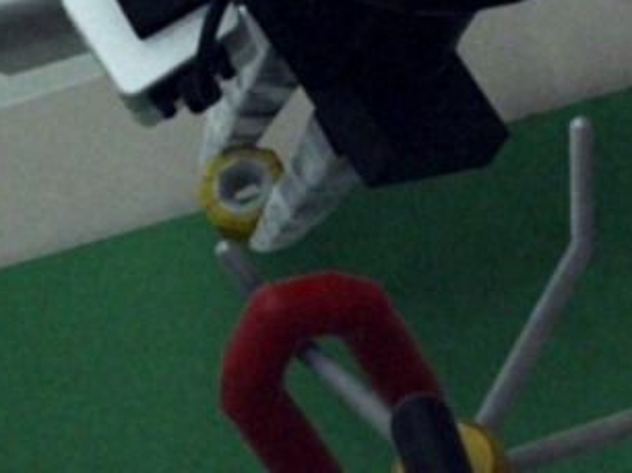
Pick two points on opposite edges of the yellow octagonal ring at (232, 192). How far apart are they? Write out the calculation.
Physical size ~ 2.8 cm
Opposite edges: (216, 227), (255, 147)
Size in the image = sqrt((255 - 216)**2 + (227 - 147)**2) = 89 px
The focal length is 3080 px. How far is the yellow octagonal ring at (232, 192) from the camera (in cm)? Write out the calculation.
Distance = focal length * physical size / size in the image = 3080 * 2.8 / 89 = 96.9 cm
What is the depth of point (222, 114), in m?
0.97
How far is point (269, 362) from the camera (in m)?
0.66
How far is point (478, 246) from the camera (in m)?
1.00
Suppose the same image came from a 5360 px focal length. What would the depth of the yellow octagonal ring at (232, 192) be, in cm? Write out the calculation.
Distance = focal length * physical size / size in the image = 5360 * 2.8 / 89 = 168.6 cm
